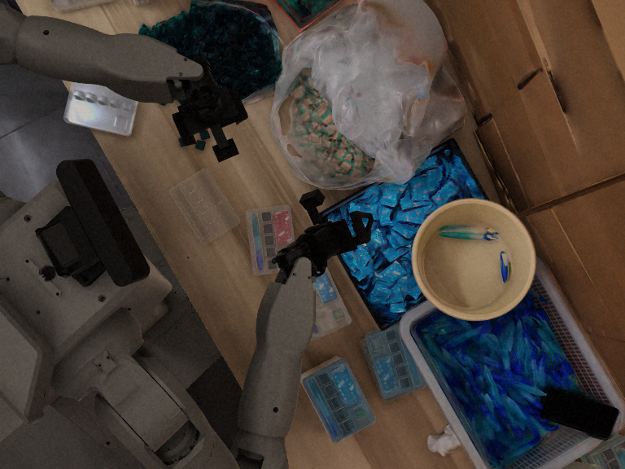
<question>At what distance from the camera does the beige plastic basin seen at (461, 278) appear, in m?</question>
<answer>about 1.88m</answer>
<question>Range to the black phone seen at (607, 416), in m?</question>
<answer>about 1.87m</answer>
<question>Depth-wise, the spot at pixel (238, 24) or the spot at pixel (41, 363): which comes first?</question>
<answer>the spot at pixel (41, 363)</answer>
<question>What distance separates the spot at pixel (54, 347) from the camera, in m?</question>
<answer>about 1.15m</answer>
<question>The spot at pixel (408, 221) and the spot at pixel (203, 461): which of them is farther from the lens?</question>
<answer>the spot at pixel (408, 221)</answer>
<question>how far away is the spot at pixel (321, 150) from the camera in this shot
Report lengths in m.</question>
<answer>about 2.01m</answer>
<question>Find the depth of the spot at pixel (553, 271). Report lengths in m.</question>
<answer>about 1.88m</answer>
